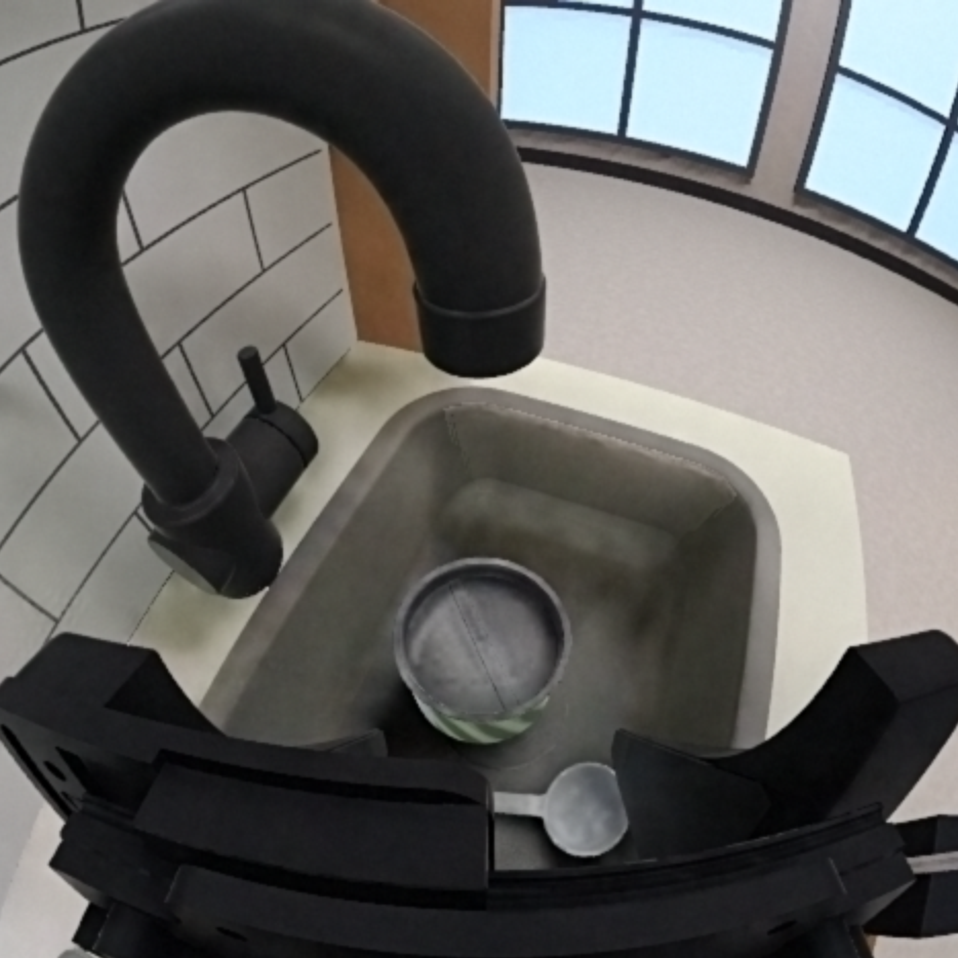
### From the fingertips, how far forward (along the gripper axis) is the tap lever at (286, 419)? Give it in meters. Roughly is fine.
0.06 m

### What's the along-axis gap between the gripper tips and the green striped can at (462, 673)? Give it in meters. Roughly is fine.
0.03 m

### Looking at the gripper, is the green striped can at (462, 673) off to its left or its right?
left

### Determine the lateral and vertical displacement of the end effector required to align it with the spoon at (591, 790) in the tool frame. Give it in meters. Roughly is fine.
right 0.04 m, then down 0.06 m

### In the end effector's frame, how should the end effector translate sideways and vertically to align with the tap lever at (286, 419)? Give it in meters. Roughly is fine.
left 0.08 m, then up 0.09 m

